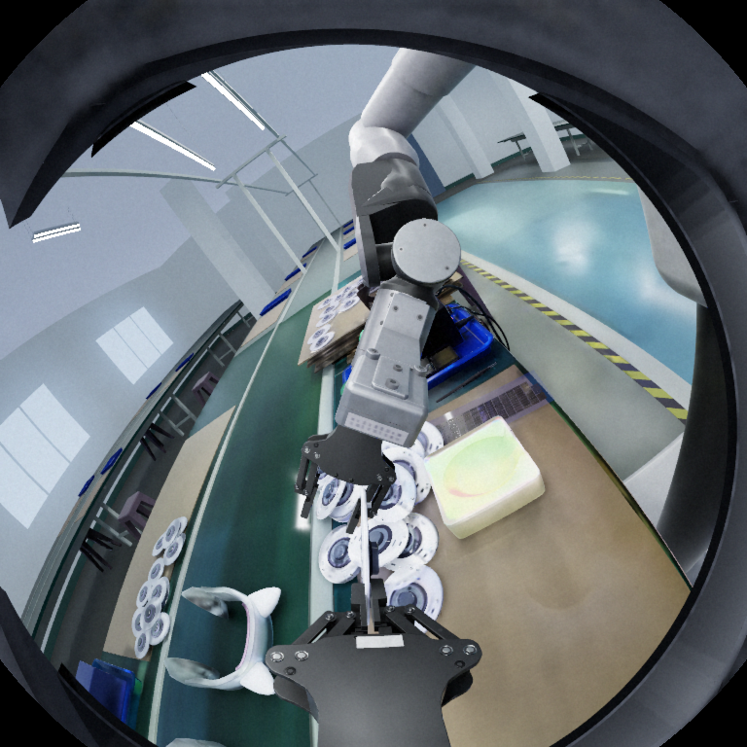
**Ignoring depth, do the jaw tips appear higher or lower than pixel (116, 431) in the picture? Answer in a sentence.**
In the picture, the jaw tips appear lower than pixel (116, 431).

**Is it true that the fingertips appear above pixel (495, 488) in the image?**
No.

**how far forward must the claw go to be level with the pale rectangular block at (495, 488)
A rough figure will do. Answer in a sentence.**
The approach-axis offset between the TCP and the pale rectangular block is 15 cm.

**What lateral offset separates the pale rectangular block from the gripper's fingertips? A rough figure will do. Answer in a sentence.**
Taken left-right from the claw, the pale rectangular block is located 15 cm right.

